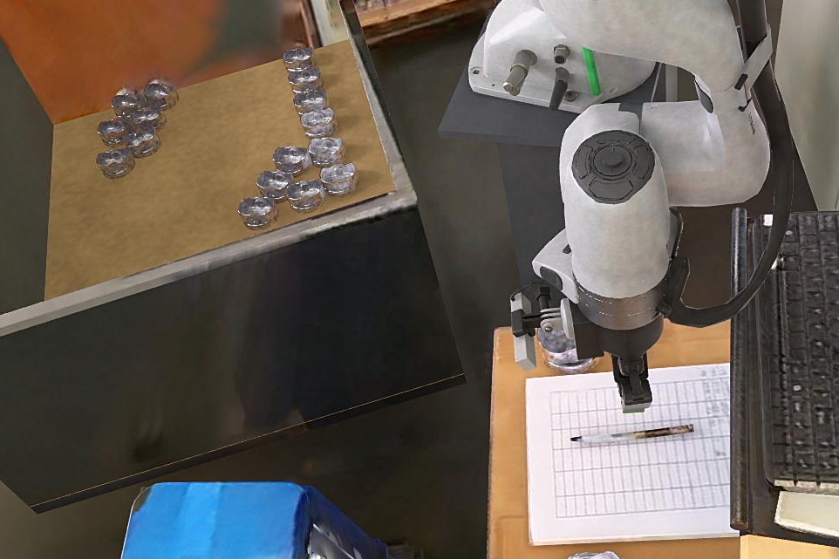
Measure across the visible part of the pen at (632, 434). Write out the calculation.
Actual size ~ 13.6 cm
Edges: (572, 441), (693, 428)
Size in the image = sqrt((693 - 572)**2 + (441 - 428)**2) = 122 px
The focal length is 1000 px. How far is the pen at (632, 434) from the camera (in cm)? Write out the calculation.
Distance from the camera = focal length * actual size / size in the image = 1000 * 13.6 / 122 = 111.5 cm
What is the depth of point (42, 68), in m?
2.37
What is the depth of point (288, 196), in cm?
210.2
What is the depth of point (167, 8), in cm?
234.1
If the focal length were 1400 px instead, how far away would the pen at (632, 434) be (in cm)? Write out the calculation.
Distance from the camera = focal length * actual size / size in the image = 1400 * 13.6 / 122 = 156.1 cm
